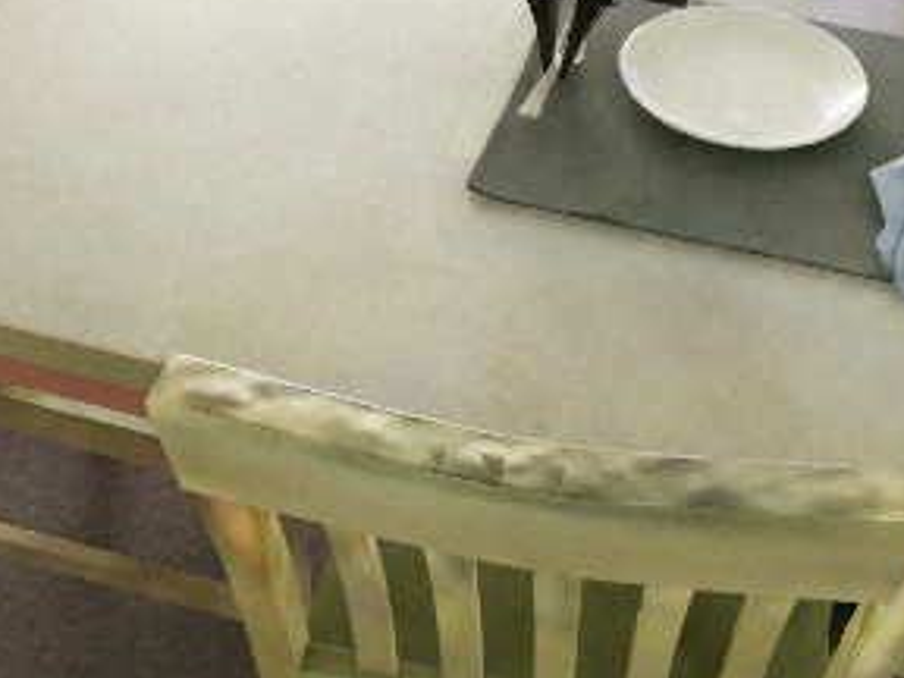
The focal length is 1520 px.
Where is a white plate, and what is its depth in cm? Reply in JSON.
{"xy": [726, 64], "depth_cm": 123.8}
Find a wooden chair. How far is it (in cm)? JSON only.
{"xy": [663, 613], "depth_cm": 86.5}
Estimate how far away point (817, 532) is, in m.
0.742
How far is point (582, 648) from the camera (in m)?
1.175
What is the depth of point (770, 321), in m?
1.023
